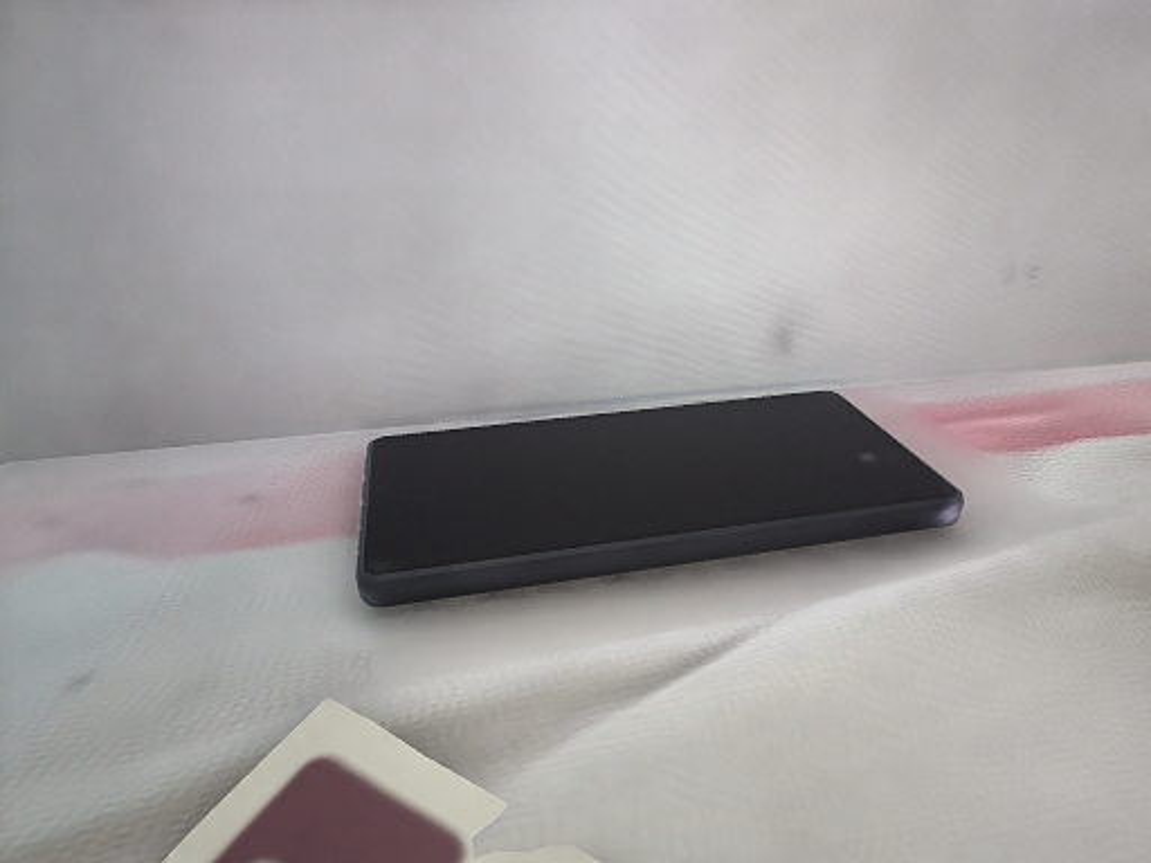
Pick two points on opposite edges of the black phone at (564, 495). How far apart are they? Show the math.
Actual size ≈ 15.5 cm
Opposite edges: (359, 525), (906, 447)
Apparent size = √((906 − 359)² + (525 − 447)²) = 553 px
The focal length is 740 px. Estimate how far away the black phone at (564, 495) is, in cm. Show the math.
Depth = focal length × actual size / apparent size = 740 × 15.5 / 553 = 20.7 cm
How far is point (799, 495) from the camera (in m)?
0.195
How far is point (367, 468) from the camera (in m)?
0.211
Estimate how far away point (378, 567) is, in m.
0.170
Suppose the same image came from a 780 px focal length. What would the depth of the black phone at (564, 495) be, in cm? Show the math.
Depth = focal length × actual size / apparent size = 780 × 15.5 / 553 = 21.9 cm
